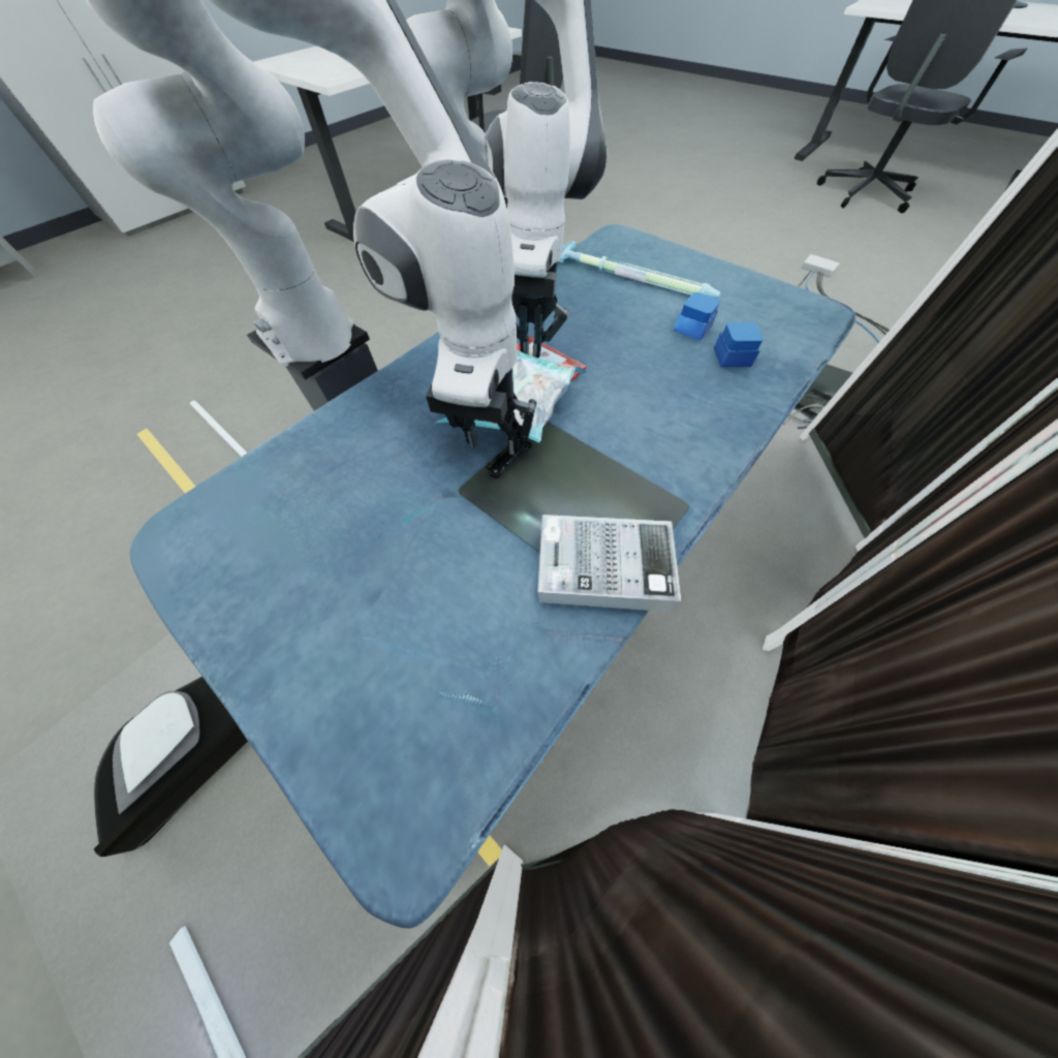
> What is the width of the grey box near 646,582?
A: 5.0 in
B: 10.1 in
A
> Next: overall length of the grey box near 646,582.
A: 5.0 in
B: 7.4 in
B
